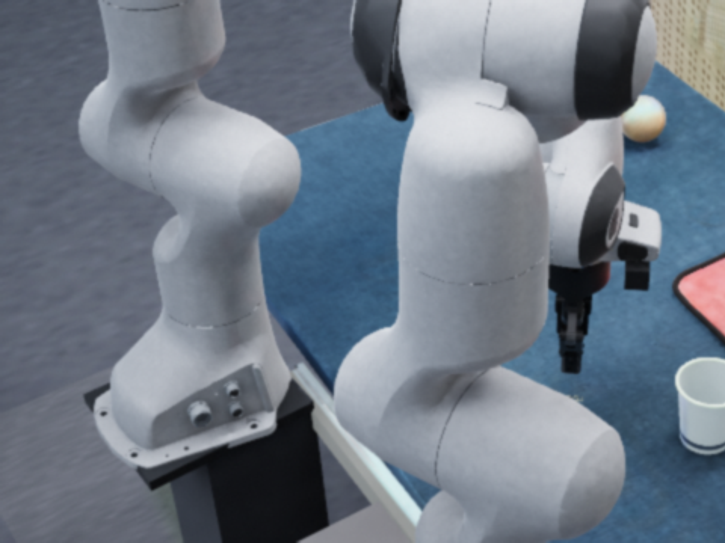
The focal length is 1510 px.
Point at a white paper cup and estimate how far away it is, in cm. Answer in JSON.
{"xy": [724, 383], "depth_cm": 166.1}
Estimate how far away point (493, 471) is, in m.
1.146
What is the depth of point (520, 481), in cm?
113.7
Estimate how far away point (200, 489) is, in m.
1.754
